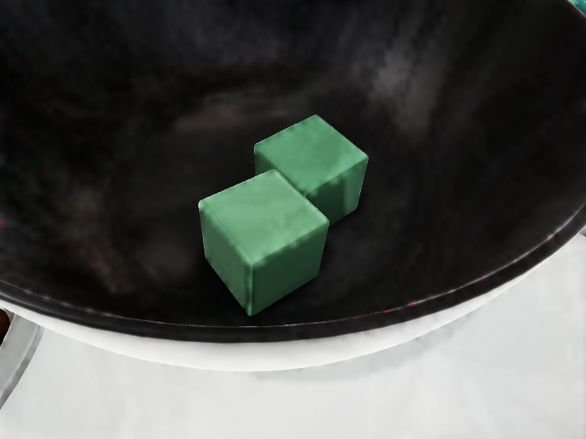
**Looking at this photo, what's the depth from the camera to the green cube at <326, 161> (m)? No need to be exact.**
0.12

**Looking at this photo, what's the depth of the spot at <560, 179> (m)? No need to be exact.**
0.09

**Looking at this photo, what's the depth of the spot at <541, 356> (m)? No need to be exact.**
0.15

